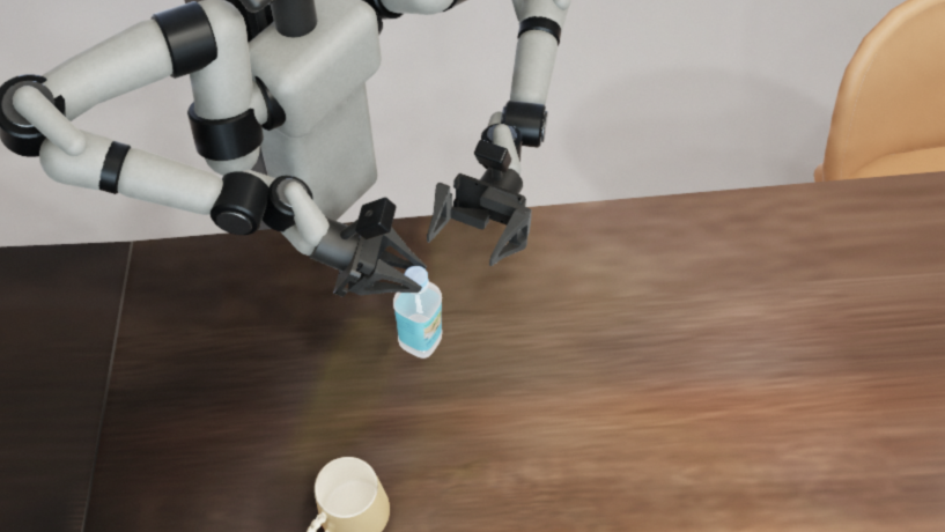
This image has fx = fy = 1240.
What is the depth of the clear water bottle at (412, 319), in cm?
173.6
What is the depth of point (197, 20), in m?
1.587
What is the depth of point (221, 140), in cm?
166.9
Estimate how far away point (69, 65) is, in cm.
155.2
